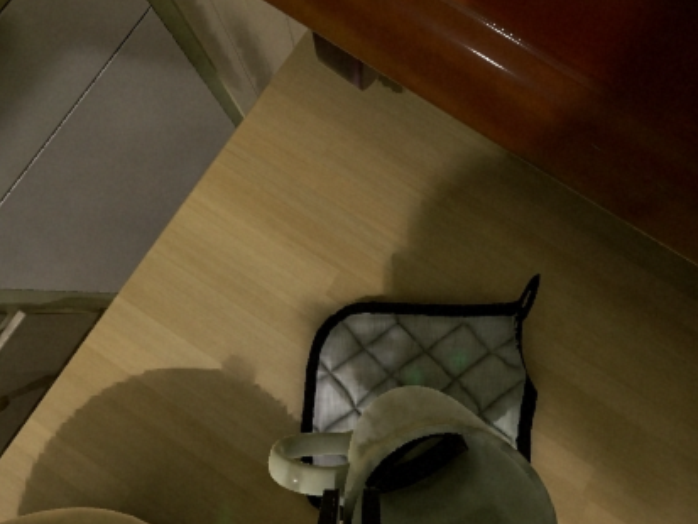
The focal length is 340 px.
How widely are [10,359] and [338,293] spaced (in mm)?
863

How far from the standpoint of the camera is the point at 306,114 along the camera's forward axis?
28.1 cm

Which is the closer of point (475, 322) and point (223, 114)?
point (475, 322)

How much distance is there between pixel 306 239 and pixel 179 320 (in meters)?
0.12

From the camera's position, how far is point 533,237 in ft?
0.86

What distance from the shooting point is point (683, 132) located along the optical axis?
0.11m

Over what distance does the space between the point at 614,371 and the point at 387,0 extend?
0.29 meters

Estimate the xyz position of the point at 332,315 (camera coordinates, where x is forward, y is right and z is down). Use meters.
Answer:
(0.253, -0.011, 0.040)

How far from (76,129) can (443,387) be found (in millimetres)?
721

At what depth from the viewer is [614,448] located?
24.2cm

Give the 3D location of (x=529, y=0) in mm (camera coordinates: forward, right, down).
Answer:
(114, 62, -88)

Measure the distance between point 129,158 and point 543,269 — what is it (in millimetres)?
805

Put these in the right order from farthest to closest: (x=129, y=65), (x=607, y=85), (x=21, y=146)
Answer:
1. (x=129, y=65)
2. (x=21, y=146)
3. (x=607, y=85)

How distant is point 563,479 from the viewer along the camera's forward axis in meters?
0.24

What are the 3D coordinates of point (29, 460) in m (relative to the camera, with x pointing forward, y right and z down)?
(0.255, -0.233, 0.146)

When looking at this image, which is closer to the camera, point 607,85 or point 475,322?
point 607,85

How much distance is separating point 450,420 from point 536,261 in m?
0.18

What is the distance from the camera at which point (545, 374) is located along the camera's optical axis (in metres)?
0.25

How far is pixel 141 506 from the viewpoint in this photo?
248mm

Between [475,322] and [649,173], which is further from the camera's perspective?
[475,322]

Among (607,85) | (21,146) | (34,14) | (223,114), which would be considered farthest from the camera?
(223,114)

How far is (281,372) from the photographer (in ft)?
0.84

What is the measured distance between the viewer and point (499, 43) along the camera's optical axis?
11.5 centimetres
